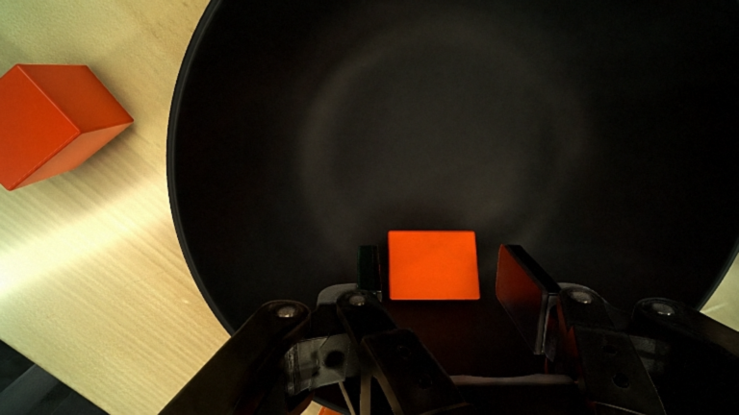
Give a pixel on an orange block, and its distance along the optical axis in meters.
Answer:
(409, 258), 0.171 meters

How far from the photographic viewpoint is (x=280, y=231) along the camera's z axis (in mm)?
168

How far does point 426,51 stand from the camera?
0.543 feet

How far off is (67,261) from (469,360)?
0.185 m

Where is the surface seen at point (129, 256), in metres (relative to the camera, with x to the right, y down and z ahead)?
(-0.111, 0.023, 0.194)

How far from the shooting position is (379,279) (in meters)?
0.128

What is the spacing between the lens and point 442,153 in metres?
0.178

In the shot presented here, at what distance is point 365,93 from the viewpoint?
0.170 metres

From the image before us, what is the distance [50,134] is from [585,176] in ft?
0.651

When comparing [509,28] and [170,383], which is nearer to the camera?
[509,28]

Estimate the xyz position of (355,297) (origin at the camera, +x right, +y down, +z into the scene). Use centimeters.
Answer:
(-0.4, 2.4, 11.3)

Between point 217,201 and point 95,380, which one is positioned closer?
point 217,201

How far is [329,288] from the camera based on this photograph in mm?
128

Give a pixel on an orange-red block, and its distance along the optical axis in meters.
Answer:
[34,112], 0.138 meters

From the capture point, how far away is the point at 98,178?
0.183 metres

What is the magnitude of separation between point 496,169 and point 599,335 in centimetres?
10.1

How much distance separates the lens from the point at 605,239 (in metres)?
0.166

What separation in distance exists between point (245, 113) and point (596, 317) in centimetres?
12.2

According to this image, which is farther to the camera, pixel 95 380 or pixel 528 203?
pixel 95 380
